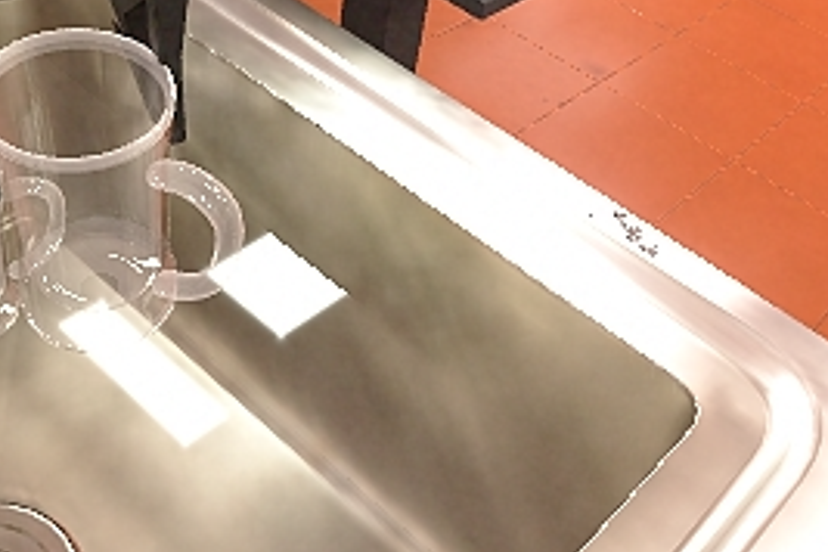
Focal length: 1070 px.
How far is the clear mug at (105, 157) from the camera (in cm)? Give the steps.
Physical size: about 13.6 cm
Edges: (74, 28), (149, 334)
Size in pixels = sqrt((149 - 74)^2 + (334 - 28)^2) = 315 px
Distance = focal length * physical size / size in pixels = 1070 * 13.6 / 315 = 46.2 cm
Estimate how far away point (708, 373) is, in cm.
44.9
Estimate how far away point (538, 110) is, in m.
1.996
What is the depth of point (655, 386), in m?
0.454
